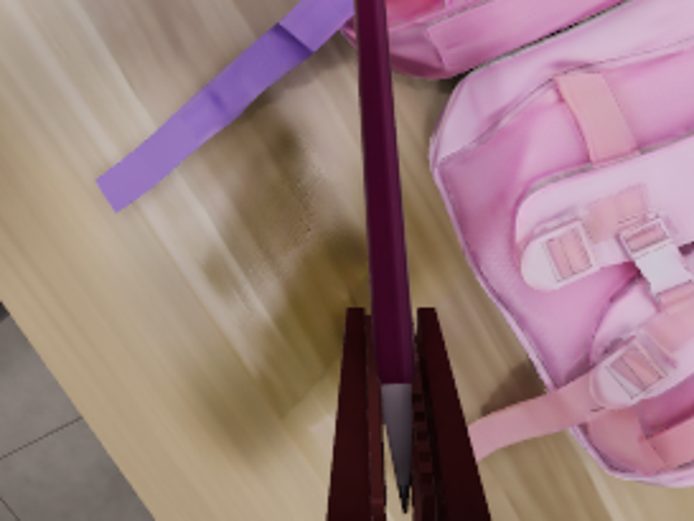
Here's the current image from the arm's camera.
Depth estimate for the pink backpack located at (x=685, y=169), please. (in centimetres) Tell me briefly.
Roughly 34.3 cm.
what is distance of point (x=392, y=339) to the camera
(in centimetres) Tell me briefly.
12.9 cm.
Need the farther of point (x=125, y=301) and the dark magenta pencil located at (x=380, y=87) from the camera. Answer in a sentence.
That would be point (x=125, y=301).
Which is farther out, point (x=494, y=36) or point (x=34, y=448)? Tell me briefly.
Probably point (x=34, y=448).
